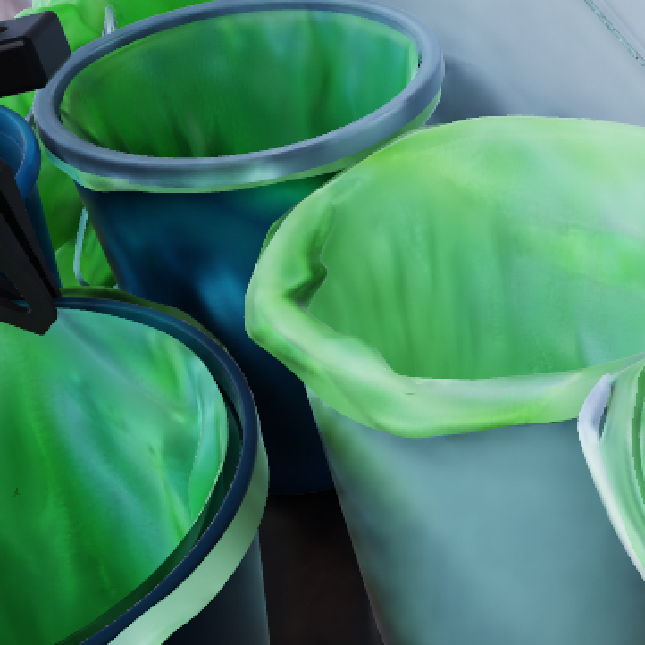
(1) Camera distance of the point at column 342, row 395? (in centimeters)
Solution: Somewhere near 53.3 centimeters.
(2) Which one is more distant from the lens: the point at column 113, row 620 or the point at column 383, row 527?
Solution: The point at column 383, row 527 is the more distant one.
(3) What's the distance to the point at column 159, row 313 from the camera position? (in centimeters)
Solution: It's 56.9 centimeters away.
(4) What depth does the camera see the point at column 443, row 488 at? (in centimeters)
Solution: 56.6 centimeters.
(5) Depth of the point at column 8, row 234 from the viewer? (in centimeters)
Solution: Roughly 56.5 centimeters.
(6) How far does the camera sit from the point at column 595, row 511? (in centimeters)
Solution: It's 56.7 centimeters away.
